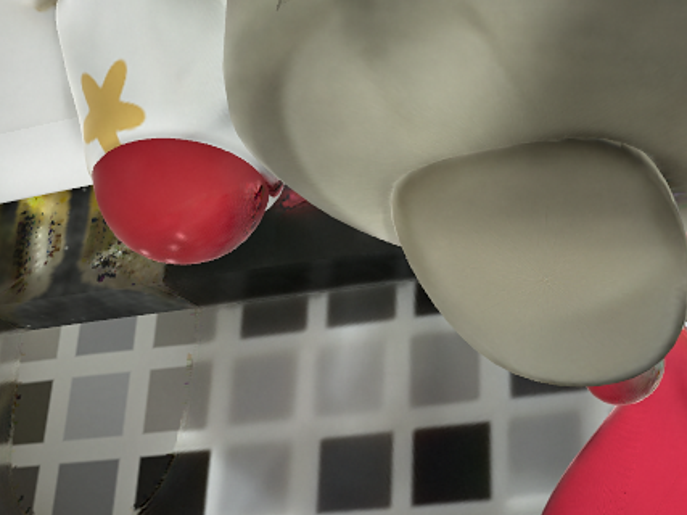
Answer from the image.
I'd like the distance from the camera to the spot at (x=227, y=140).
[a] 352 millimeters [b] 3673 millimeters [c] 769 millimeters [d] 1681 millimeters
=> [a] 352 millimeters
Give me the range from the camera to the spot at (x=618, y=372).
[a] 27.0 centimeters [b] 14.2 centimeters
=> [b] 14.2 centimeters
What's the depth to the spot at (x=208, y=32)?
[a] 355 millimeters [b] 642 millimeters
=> [a] 355 millimeters
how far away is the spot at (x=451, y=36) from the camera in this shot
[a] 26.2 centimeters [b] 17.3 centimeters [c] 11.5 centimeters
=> [c] 11.5 centimeters
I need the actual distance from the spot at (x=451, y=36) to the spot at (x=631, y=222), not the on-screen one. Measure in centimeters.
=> 2.8 centimeters
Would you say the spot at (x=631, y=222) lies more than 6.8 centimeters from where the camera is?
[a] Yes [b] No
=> [a] Yes
